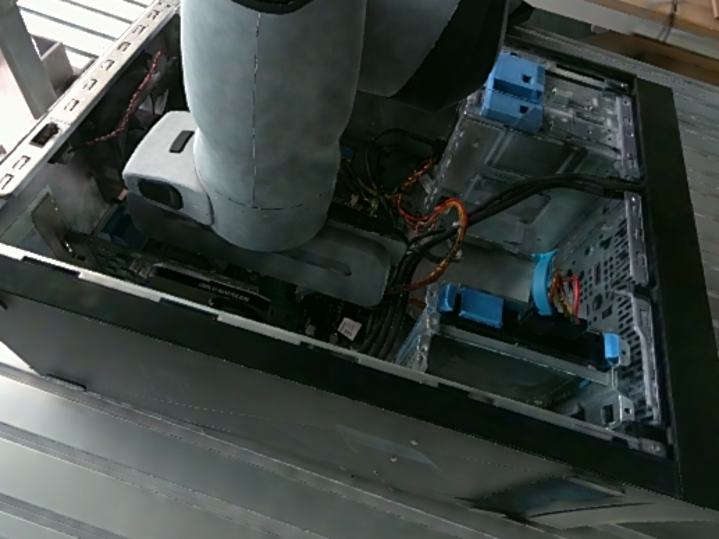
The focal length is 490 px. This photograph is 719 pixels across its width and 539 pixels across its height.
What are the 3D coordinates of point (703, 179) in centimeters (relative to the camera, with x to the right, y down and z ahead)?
(45.4, -11.9, 65.4)

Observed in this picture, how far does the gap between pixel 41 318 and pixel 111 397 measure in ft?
0.48

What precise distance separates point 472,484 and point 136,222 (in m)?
0.30

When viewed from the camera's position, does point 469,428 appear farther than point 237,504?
No

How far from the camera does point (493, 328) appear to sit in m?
0.31

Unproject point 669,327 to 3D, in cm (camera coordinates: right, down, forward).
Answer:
(18.8, 3.5, 30.3)

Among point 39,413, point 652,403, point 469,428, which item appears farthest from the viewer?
point 39,413

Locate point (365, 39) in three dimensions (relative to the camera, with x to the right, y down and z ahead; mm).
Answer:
(3, -130, 274)

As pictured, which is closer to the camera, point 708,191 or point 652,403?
point 652,403

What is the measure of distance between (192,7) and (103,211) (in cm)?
25.6

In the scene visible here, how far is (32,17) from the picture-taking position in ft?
1.96

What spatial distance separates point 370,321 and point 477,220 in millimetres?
127

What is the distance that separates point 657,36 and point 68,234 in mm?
1158

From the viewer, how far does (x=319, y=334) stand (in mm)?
429

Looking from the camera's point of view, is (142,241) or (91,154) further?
(142,241)

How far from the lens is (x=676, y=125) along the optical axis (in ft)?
1.35

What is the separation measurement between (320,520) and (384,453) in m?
0.09

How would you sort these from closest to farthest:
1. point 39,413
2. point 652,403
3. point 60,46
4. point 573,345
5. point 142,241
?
point 652,403 < point 573,345 < point 39,413 < point 142,241 < point 60,46

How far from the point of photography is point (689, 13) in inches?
39.03

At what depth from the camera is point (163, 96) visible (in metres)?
0.40

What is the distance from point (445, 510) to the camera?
0.39 m

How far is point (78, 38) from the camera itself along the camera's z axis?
59.2 cm

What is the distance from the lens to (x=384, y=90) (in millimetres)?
309
